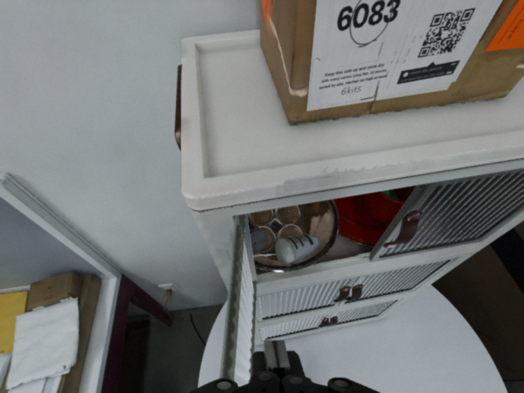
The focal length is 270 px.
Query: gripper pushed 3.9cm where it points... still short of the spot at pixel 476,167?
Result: yes
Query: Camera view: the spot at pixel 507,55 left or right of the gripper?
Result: right
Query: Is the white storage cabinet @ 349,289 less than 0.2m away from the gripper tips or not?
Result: no
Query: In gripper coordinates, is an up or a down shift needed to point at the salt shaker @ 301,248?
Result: up
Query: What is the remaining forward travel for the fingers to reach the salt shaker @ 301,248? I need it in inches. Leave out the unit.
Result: 9.5
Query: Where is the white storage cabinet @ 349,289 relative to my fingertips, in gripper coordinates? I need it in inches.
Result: 6.5 to the right, 1.6 down and 15.0 forward
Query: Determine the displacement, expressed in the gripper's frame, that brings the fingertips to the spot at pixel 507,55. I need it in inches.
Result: 8.9 to the right, 9.4 up and 2.7 forward
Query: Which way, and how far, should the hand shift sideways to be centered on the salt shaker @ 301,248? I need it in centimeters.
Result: 5.1 to the right
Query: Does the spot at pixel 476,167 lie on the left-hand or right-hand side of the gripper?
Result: right
